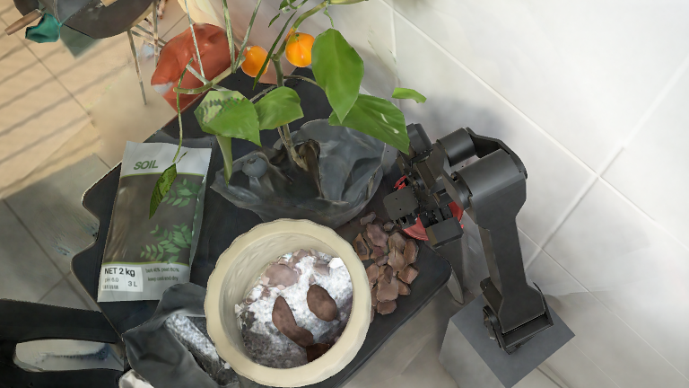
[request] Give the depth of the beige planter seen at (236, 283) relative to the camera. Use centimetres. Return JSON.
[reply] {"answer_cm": 106.5}
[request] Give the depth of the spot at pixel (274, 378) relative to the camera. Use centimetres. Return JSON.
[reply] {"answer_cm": 89.3}
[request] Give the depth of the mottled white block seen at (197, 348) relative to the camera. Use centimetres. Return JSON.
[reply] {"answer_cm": 113.3}
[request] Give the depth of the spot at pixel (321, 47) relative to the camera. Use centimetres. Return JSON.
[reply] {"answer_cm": 66.2}
